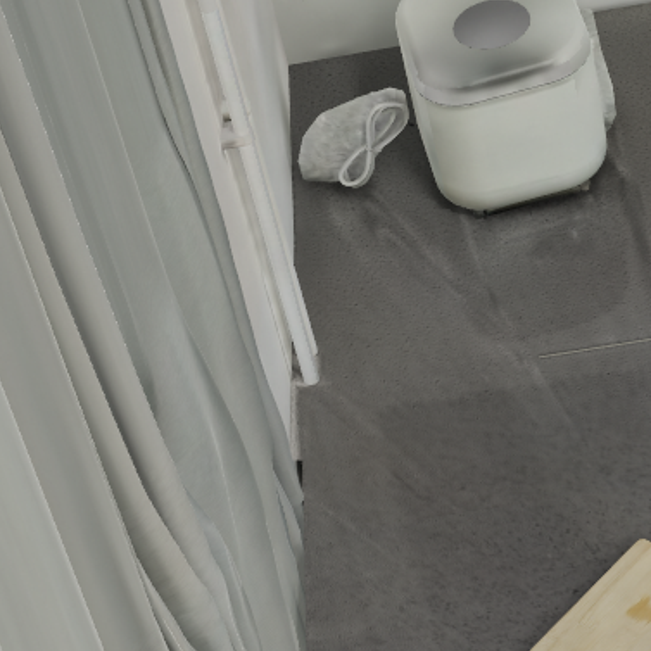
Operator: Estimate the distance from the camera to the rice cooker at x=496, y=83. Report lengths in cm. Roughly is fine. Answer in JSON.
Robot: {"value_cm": 310}
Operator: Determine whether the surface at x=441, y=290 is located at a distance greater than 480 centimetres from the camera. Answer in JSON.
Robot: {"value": false}
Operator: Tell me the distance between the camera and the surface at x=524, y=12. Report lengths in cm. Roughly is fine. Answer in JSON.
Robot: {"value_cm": 316}
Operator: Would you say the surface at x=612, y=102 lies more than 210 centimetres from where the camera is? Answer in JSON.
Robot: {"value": true}
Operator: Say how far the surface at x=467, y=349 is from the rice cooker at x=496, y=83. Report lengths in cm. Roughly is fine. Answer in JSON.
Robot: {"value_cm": 28}
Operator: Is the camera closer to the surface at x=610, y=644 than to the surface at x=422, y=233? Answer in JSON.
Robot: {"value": true}
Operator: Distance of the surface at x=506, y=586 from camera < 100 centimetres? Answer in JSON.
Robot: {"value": false}
